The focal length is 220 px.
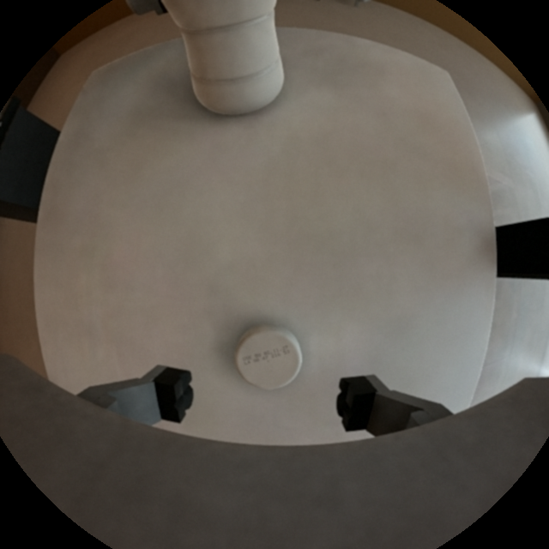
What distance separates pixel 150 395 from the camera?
0.061m

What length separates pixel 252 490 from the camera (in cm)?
2.0

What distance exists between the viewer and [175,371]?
7.4cm

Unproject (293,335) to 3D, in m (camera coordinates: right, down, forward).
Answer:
(0.011, 0.036, 0.126)

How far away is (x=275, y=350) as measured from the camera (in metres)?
0.116

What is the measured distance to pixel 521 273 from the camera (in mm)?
103

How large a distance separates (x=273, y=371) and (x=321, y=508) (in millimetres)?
102

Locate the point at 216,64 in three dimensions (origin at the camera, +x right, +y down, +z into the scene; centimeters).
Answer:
(-3.1, -11.4, 7.7)

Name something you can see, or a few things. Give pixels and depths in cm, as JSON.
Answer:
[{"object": "white bottle cap", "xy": [278, 364], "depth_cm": 11.6}]

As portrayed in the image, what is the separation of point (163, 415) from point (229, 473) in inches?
2.28

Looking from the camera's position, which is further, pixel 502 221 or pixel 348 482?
pixel 502 221

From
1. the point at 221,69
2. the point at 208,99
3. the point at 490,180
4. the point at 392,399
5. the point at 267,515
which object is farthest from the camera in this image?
the point at 490,180

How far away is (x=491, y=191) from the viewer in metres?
0.818

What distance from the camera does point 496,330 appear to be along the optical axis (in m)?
0.836

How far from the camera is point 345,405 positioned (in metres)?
0.073

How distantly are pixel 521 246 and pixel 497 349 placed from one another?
1.539 m

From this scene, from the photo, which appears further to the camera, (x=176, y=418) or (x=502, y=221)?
(x=502, y=221)

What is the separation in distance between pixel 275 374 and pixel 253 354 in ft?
0.057
